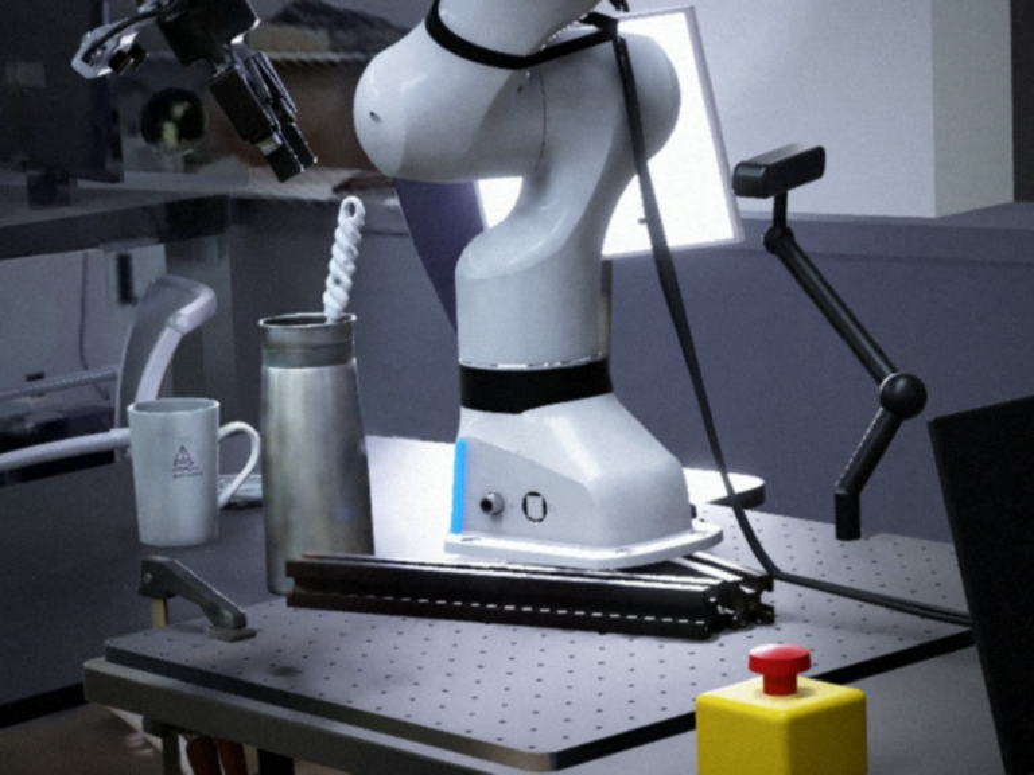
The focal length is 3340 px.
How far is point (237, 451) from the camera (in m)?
3.553
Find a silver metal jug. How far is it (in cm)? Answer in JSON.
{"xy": [313, 448], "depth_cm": 279.9}
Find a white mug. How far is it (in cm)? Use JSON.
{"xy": [170, 428], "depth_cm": 304.1}
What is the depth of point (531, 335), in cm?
252.3
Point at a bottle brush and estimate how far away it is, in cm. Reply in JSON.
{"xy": [335, 308], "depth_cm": 279.3}
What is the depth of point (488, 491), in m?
2.540
